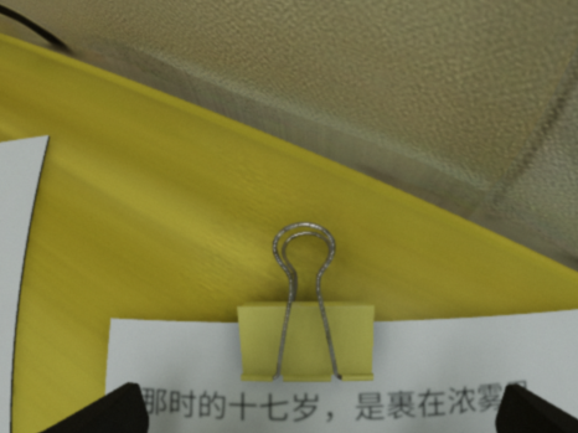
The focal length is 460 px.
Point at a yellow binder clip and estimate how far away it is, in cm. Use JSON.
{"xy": [282, 330], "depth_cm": 16.0}
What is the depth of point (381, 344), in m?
0.171
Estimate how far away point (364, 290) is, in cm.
18.4
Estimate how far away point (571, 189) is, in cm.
15.4
